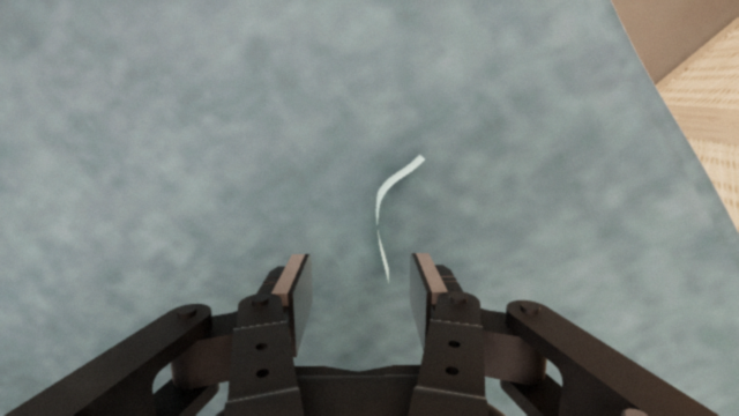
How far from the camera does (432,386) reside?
0.071m

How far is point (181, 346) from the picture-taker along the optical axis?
9.7 cm

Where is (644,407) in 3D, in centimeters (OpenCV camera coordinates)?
(5.1, 3.7, 7.3)

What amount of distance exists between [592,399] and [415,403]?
0.145 ft

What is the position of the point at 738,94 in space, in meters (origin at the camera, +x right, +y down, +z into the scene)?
(0.643, -0.198, 0.692)

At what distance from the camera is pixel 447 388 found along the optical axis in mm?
71

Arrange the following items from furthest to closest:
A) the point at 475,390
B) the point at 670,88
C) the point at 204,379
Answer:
the point at 670,88 → the point at 204,379 → the point at 475,390

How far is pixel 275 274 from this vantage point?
14.4cm

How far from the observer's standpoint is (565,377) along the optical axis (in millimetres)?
89

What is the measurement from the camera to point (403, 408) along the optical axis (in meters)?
0.074

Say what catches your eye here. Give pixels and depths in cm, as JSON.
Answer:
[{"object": "light teal strip", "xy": [417, 162], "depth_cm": 19.8}]

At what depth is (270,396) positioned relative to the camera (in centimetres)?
6.6

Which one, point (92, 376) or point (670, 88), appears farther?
point (670, 88)

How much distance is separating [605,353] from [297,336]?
0.086 m

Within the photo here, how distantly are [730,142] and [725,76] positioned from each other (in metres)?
0.182

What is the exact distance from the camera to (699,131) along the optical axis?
2.343 feet

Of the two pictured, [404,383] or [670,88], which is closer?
[404,383]

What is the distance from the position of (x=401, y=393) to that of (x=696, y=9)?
46.32 inches
